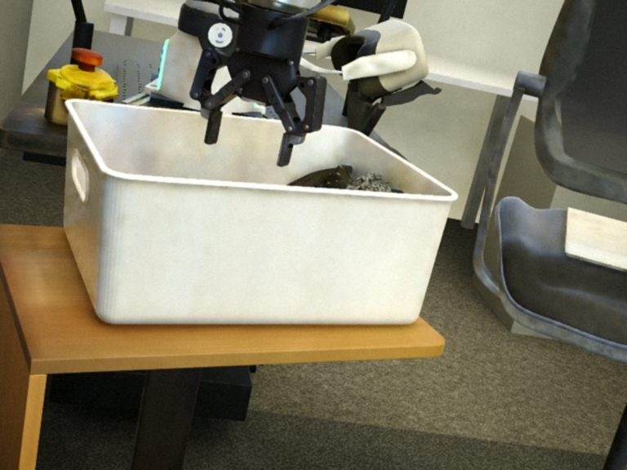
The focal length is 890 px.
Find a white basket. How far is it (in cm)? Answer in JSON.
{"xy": [226, 250], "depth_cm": 86.5}
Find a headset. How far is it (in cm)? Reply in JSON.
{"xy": [368, 60], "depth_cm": 130.1}
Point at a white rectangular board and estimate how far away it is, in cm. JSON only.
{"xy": [602, 232], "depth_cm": 126.3}
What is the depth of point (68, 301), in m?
0.893
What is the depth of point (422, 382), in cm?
249.3
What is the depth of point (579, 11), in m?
0.951
